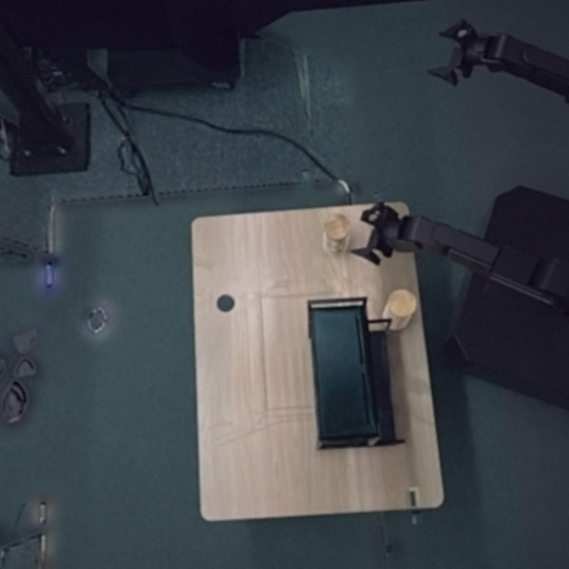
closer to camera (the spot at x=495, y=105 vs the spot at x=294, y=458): The spot at x=294, y=458.
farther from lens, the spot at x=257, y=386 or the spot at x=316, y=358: The spot at x=257, y=386.
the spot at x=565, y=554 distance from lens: 7.5 feet.
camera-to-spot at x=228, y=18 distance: 8.8 feet.
